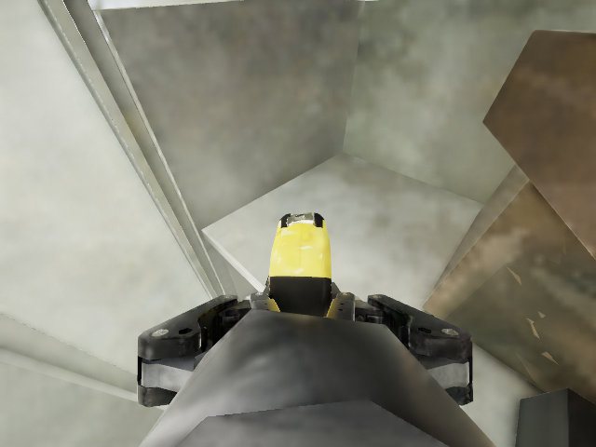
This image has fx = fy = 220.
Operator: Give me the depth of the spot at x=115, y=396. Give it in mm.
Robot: 260 mm.
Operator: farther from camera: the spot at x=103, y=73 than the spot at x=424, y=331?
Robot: Yes.
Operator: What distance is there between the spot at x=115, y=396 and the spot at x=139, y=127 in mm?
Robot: 315 mm.
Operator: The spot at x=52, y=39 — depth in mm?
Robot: 154 mm.
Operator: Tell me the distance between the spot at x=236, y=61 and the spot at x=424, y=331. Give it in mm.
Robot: 346 mm.
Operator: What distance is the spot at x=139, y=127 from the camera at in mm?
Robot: 221 mm.
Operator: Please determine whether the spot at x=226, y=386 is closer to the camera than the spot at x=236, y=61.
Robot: Yes.
